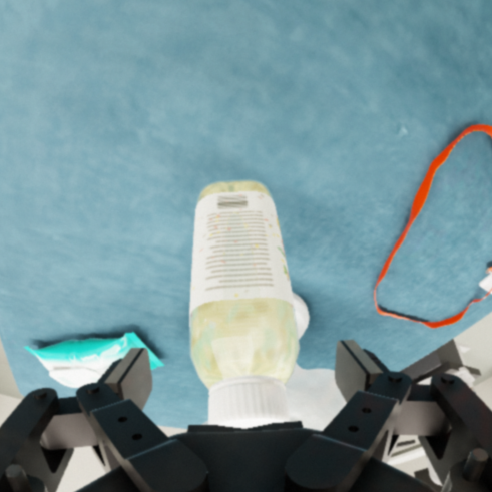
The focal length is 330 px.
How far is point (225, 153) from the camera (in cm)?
22.4
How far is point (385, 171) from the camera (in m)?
0.237
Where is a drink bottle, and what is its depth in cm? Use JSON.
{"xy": [221, 322], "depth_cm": 16.1}
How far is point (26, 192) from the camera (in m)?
0.231
